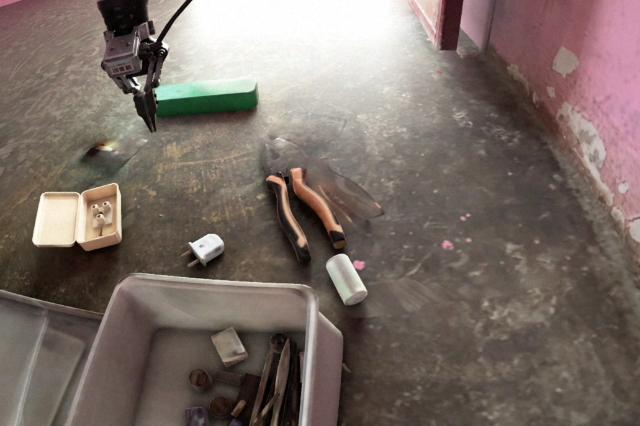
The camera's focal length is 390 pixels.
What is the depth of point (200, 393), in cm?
32.6
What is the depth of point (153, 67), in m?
0.469
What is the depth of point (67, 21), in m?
1.269
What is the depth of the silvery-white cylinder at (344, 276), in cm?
42.8
